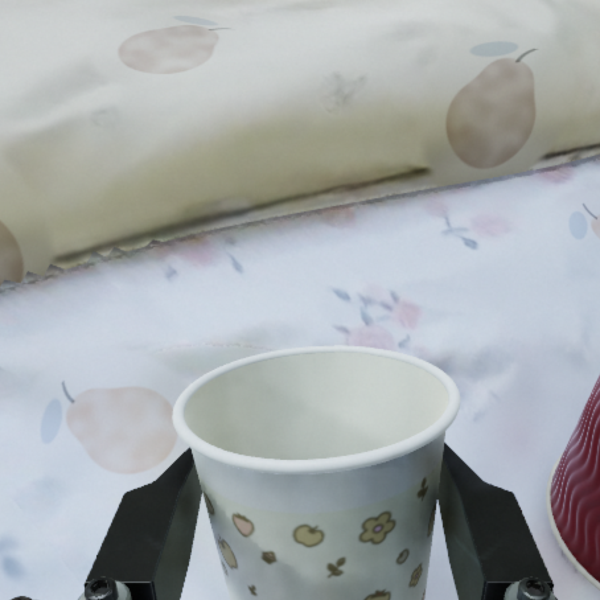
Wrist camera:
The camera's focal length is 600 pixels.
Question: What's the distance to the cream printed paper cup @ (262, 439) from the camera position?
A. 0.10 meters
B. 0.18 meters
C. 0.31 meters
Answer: B

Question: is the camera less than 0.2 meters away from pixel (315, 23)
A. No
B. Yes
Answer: A

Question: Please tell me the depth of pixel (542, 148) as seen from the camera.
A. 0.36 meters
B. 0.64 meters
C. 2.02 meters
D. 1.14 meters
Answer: A

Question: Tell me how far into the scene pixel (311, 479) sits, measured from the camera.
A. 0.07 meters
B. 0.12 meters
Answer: B

